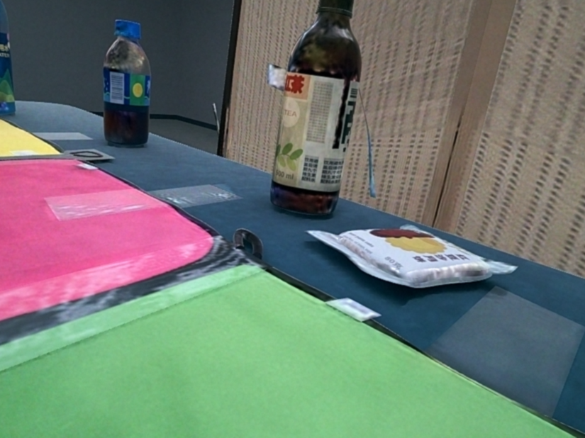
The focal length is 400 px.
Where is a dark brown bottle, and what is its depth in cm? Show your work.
Pixel: (298, 165)
Opposite edges: (307, 29), (324, 214)
Size in the image = √((324 − 307)² + (214 − 29)²) = 186 px
Actual size ≈ 15.7 cm
Distance = focal length × actual size / size in the image = 400 × 15.7 / 186 = 33.8 cm
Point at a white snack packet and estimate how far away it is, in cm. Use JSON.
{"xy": [400, 256], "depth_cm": 25.2}
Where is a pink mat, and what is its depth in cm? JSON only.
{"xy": [11, 205], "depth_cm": 28.6}
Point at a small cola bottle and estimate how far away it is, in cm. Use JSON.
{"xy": [120, 69], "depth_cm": 51.2}
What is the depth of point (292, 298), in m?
0.215
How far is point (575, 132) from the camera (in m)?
0.633
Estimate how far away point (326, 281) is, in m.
0.249
